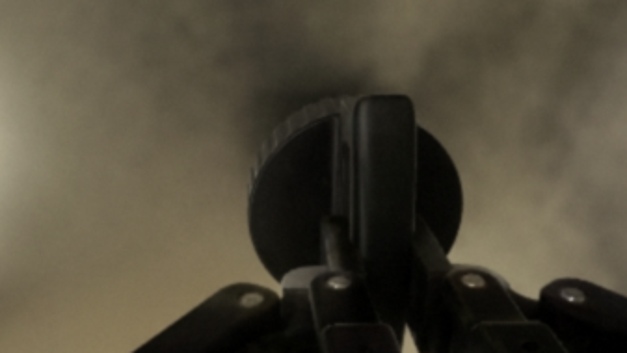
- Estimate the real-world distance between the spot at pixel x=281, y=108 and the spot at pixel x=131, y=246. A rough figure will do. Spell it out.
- nine centimetres
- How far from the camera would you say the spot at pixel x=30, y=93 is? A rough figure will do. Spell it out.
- twenty-three centimetres
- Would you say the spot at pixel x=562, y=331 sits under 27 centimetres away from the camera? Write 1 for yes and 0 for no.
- 1
